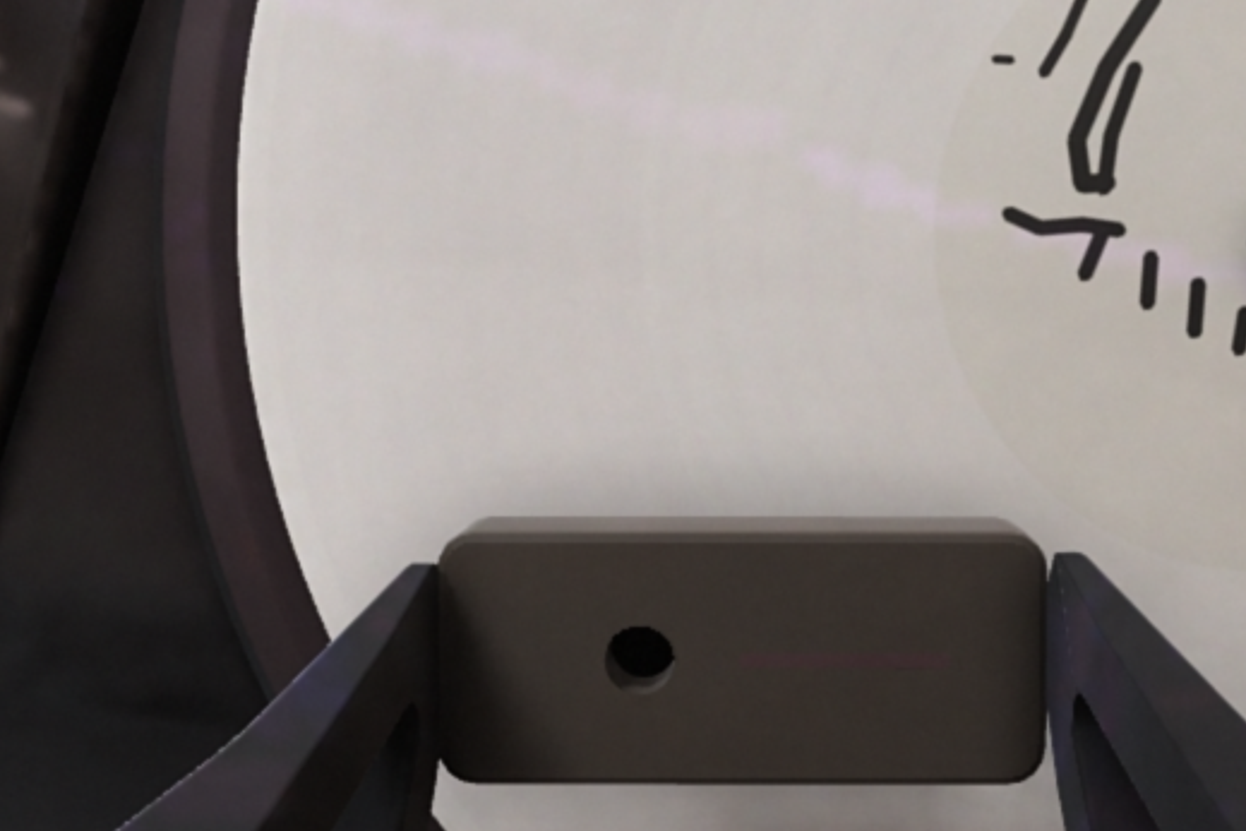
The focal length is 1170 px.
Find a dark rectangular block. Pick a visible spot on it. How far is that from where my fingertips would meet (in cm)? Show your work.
Where the fingertips would meet: pixel (743, 595), depth ≈ 13.3 cm
Dark rectangular block: pixel (613, 625), depth ≈ 13.0 cm
Forward = object depth - fingertip depth = 13.0 - 13.3 = -0.3 cm
Right of the fingertips ≈ -1.5 cm
Down from the fingertips ≈ 0.3 cm
Total distance = √(forward² + right² + down²) = √((-0.3)² + (-1.5)² + 0.3²) = 1.6 cm
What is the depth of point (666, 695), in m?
0.131
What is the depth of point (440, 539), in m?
0.170
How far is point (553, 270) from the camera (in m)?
0.168
